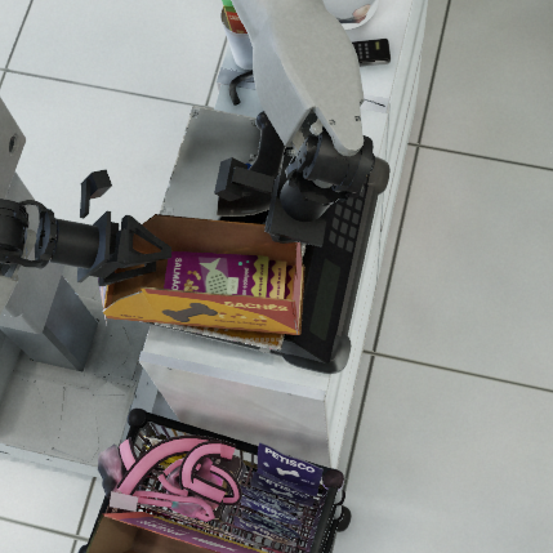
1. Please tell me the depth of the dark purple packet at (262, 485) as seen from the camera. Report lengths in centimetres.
about 179 centimeters
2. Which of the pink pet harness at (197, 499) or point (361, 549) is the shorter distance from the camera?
the pink pet harness at (197, 499)
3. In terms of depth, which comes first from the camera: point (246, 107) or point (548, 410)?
point (246, 107)
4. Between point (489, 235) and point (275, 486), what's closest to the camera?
point (275, 486)
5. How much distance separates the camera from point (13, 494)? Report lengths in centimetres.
about 236 centimeters
